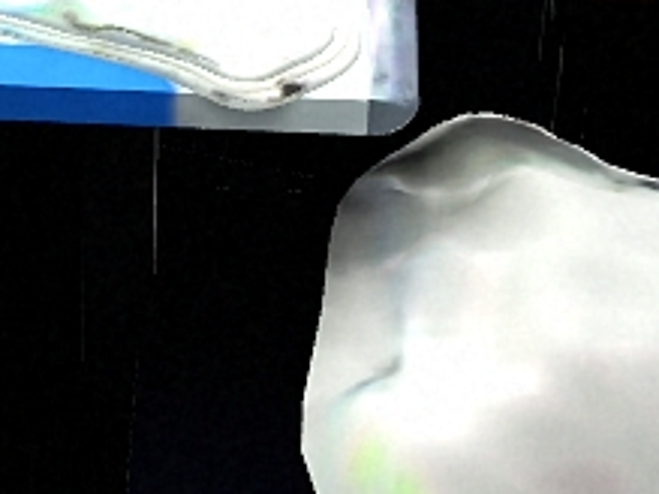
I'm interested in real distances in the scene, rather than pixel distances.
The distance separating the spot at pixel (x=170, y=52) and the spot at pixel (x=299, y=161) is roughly 112 cm.
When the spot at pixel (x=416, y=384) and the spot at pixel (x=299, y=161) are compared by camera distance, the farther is the spot at pixel (x=299, y=161).
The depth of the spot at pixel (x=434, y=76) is 406 cm.
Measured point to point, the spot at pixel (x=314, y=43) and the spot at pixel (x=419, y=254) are 22 cm apart.
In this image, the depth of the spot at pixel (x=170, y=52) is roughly 280 cm.
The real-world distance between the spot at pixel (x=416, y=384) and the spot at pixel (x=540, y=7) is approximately 156 cm.
